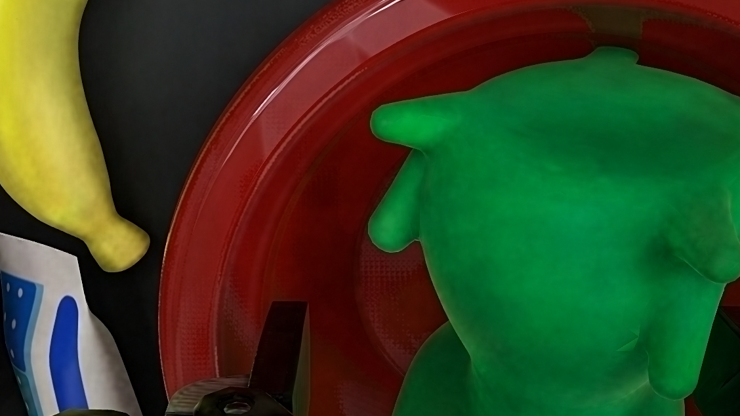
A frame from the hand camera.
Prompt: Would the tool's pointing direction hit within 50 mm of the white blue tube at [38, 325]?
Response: nope

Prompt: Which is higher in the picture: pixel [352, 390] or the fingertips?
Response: the fingertips

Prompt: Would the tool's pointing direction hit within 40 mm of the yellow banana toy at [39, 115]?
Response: nope

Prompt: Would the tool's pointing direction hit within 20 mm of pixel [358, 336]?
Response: nope

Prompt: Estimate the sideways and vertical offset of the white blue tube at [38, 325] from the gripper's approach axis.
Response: left: 108 mm, then down: 16 mm

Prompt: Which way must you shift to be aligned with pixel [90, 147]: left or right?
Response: left

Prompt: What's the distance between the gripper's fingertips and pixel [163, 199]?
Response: 102 mm

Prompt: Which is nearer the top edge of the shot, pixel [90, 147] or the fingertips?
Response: pixel [90, 147]

